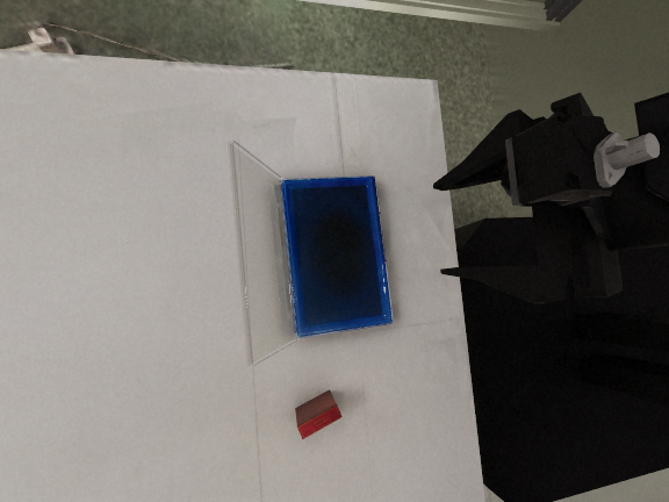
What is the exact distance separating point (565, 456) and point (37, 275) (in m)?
0.919

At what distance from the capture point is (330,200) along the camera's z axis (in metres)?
0.306

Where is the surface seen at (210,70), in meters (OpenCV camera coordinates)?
(-0.106, -0.160, 0.322)

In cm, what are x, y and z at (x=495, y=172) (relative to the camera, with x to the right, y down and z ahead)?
(11.3, -5.5, 22.9)

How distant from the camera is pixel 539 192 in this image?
10.7cm

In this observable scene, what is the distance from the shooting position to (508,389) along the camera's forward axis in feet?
2.248

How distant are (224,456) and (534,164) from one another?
1.000 ft

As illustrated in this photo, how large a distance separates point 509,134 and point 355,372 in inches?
9.02

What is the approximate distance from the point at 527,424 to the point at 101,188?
2.676 ft

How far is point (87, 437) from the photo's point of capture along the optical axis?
0.279 meters

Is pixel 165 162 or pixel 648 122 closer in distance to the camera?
pixel 648 122

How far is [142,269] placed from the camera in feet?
0.973

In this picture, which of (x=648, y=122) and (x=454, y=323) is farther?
(x=454, y=323)

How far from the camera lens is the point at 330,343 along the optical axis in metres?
0.310

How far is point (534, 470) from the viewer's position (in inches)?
26.54

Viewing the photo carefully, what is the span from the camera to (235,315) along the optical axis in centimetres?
30.2

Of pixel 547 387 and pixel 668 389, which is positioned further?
pixel 547 387
